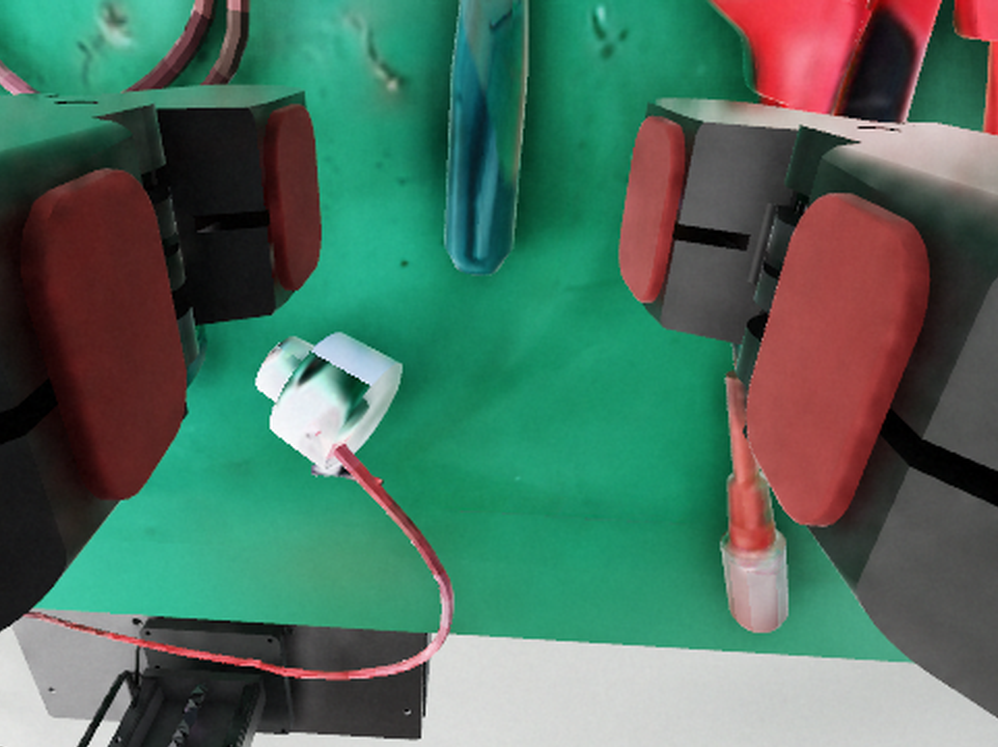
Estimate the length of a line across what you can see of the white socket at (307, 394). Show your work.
Physical span ≈ 3.6 cm
Edges: (259, 373), (377, 426)
Apparent span = √((377 − 259)² + (426 − 373)²) = 129 px
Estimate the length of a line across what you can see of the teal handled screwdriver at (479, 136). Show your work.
Physical span ≈ 1.8 cm
Edges: (448, 135), (522, 138)
Apparent span = √((522 − 448)² + (138 − 135)²) = 74 px
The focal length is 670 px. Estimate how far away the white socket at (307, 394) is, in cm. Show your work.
Distance = focal length × physical span ÷ apparent span = 670 × 3.6 ÷ 129 = 18.7 cm
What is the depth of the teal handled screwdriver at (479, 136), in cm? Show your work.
Distance = focal length × physical span ÷ apparent span = 670 × 1.8 ÷ 74 = 16.3 cm
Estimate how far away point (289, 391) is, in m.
0.17
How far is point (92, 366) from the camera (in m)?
0.07
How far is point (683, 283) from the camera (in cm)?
12.7
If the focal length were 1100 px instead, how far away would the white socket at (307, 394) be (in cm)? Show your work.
Distance = focal length × physical span ÷ apparent span = 1100 × 3.6 ÷ 129 = 30.7 cm
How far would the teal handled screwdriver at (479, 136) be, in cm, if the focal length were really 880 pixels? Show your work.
Distance = focal length × physical span ÷ apparent span = 880 × 1.8 ÷ 74 = 21.4 cm
